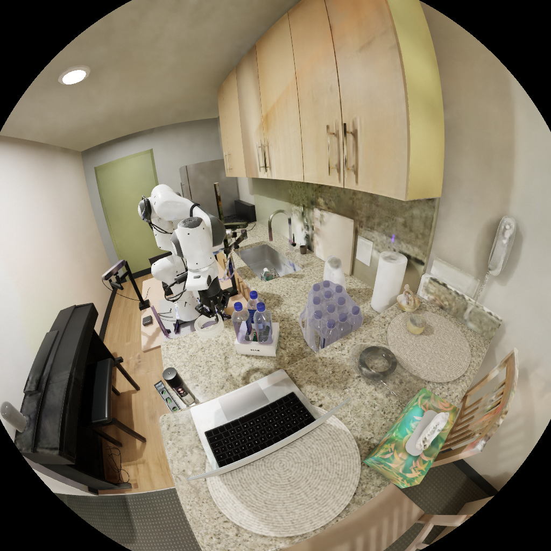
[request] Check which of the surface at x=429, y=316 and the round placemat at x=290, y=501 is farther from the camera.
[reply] surface at x=429, y=316
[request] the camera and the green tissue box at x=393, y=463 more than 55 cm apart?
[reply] No.
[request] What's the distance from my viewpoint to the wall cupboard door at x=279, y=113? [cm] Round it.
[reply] 92
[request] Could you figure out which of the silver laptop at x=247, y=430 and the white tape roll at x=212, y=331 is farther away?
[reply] white tape roll
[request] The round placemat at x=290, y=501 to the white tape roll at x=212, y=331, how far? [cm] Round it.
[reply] 54
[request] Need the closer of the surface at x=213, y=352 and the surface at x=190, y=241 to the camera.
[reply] surface at x=190, y=241
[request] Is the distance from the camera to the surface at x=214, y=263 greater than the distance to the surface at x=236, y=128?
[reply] No.
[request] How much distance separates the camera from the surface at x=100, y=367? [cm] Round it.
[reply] 117
